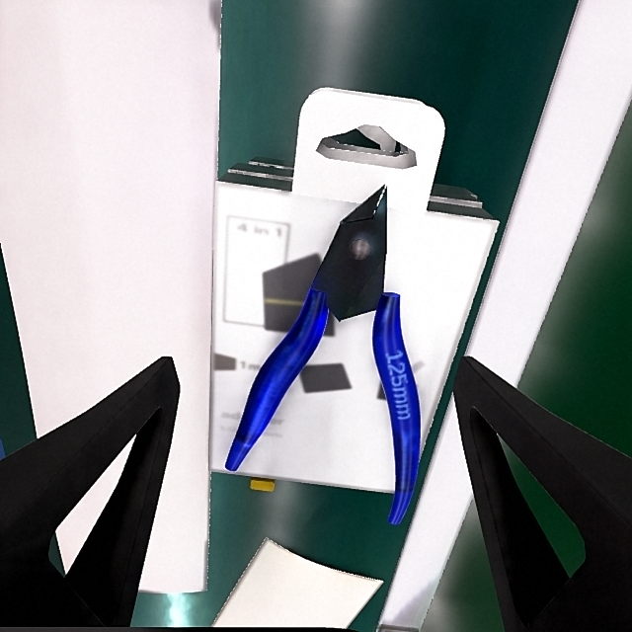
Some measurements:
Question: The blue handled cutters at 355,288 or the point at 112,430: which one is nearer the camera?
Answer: the point at 112,430

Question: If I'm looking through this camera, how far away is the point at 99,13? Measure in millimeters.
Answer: 199 mm

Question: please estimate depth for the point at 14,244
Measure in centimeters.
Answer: 24.9 cm

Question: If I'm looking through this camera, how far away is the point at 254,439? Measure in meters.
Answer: 0.181 m

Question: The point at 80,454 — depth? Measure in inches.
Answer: 3.1 in

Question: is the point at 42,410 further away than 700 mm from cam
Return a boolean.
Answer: false

